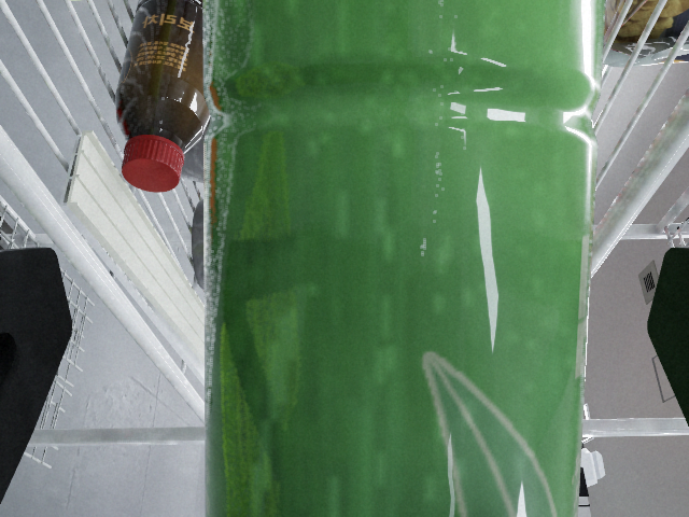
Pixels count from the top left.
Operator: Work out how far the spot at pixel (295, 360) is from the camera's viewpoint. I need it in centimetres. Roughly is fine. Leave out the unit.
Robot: 7
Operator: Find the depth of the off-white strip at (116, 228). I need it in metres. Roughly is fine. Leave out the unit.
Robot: 0.32
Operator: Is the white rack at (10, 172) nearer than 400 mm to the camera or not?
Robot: Yes
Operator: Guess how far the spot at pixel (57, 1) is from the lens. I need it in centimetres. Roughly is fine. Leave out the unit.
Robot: 102
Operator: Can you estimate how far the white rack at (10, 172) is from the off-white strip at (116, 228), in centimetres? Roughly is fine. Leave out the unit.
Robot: 9
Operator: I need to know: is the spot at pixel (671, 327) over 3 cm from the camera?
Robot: Yes
